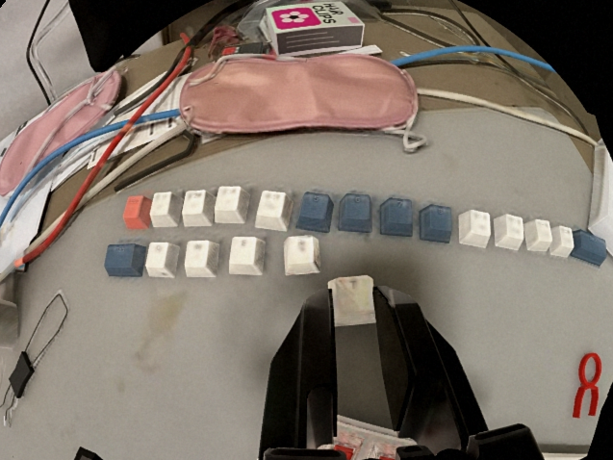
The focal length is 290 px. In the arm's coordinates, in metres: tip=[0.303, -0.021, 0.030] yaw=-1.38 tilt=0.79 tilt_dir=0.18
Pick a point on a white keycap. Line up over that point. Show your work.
White keycap: pixel (309, 261)
Going straight down, the gripper lands at: (346, 307)
Error right in the picture ≈ -0.018 m
Error up in the picture ≈ 0.021 m
Picture right, in the arm's axes = (cos(yaw), sin(yaw)) = (cos(-1.38), sin(-1.38)) = (0.190, -0.982)
Picture up, in the arm's axes = (-sin(yaw), cos(yaw)) = (0.982, 0.190)
Move = error right * picture right + error up * picture up = -0.018 * (0.190, -0.982) + 0.021 * (0.982, 0.190) = (0.017, 0.022) m
Target = tip + move = (0.303, -0.021) + (0.017, 0.022) = (0.320, 0.001) m
Distance to move = sqrt(0.017^2 + 0.022^2) = 0.028 m
Already lined up (within 0.02 m)? 0.028 >= 0.02, so no
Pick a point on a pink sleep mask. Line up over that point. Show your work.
Pink sleep mask: pixel (305, 96)
Going straight down, the gripper lands at: (346, 307)
Error right in the picture ≈ -0.025 m
Error up in the picture ≈ 0.132 m
Picture right, in the arm's axes = (cos(yaw), sin(yaw)) = (cos(-1.38), sin(-1.38)) = (0.190, -0.982)
Picture up, in the arm's axes = (-sin(yaw), cos(yaw)) = (0.982, 0.190)
Move = error right * picture right + error up * picture up = -0.025 * (0.190, -0.982) + 0.132 * (0.982, 0.190) = (0.125, 0.050) m
Target = tip + move = (0.303, -0.021) + (0.125, 0.050) = (0.428, 0.029) m
Distance to move = sqrt(0.125^2 + 0.050^2) = 0.135 m
Already lined up (within 0.02 m)? 0.135 >= 0.02, so no
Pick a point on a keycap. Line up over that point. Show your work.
Keycap: pixel (229, 213)
Going straight down, the gripper lands at: (346, 307)
Error right in the picture ≈ -0.062 m
Error up in the picture ≈ 0.048 m
Picture right, in the arm's axes = (cos(yaw), sin(yaw)) = (cos(-1.38), sin(-1.38)) = (0.190, -0.982)
Picture up, in the arm's axes = (-sin(yaw), cos(yaw)) = (0.982, 0.190)
Move = error right * picture right + error up * picture up = -0.062 * (0.190, -0.982) + 0.048 * (0.982, 0.190) = (0.035, 0.070) m
Target = tip + move = (0.303, -0.021) + (0.035, 0.070) = (0.338, 0.049) m
Distance to move = sqrt(0.035^2 + 0.070^2) = 0.078 m
Already lined up (within 0.02 m)? 0.078 >= 0.02, so no
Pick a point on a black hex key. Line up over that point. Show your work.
Black hex key: pixel (161, 166)
Going straight down, the gripper lands at: (346, 307)
Error right in the picture ≈ -0.119 m
Error up in the picture ≈ 0.086 m
Picture right, in the arm's axes = (cos(yaw), sin(yaw)) = (cos(-1.38), sin(-1.38)) = (0.190, -0.982)
Picture up, in the arm's axes = (-sin(yaw), cos(yaw)) = (0.982, 0.190)
Move = error right * picture right + error up * picture up = -0.119 * (0.190, -0.982) + 0.086 * (0.982, 0.190) = (0.062, 0.133) m
Target = tip + move = (0.303, -0.021) + (0.062, 0.133) = (0.365, 0.112) m
Distance to move = sqrt(0.062^2 + 0.133^2) = 0.147 m
Already lined up (within 0.02 m)? 0.147 >= 0.02, so no
